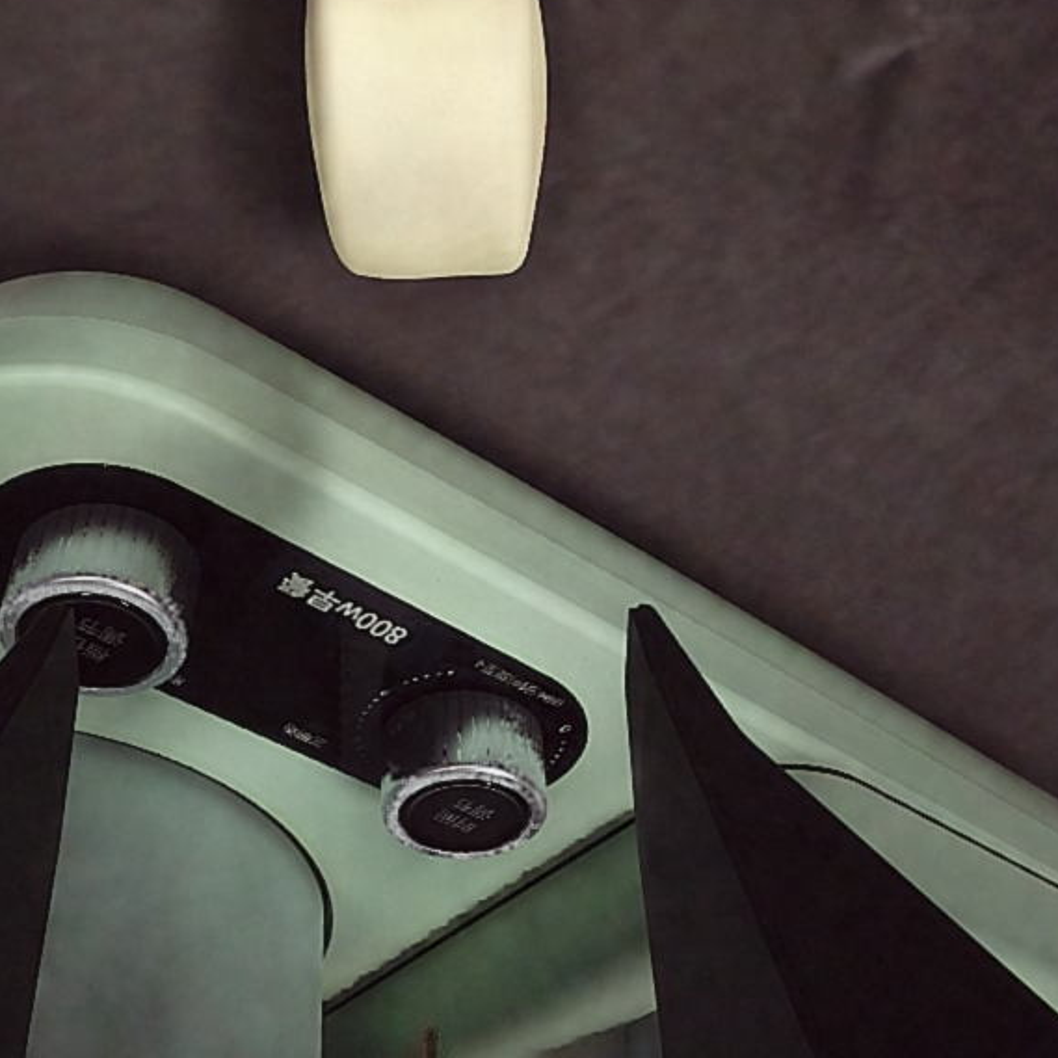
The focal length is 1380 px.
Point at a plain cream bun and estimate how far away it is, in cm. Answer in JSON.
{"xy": [467, 125], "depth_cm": 21.1}
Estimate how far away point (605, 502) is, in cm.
32.4
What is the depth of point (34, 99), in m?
0.257
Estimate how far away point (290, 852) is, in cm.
31.2
